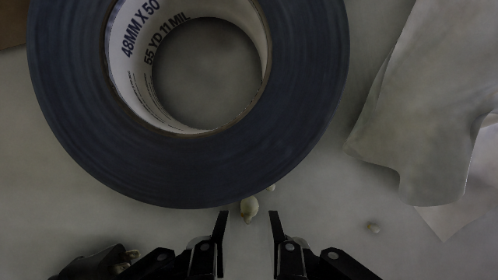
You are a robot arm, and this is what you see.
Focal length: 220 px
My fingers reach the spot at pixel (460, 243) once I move 6.8 inches to the right, 1.2 inches down and 0.9 inches forward.
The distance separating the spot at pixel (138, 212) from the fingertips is 3.4 inches.
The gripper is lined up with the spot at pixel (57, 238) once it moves 5.9 inches to the left and 0.9 inches down.
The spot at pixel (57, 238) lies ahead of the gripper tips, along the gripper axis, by 0.6 inches.
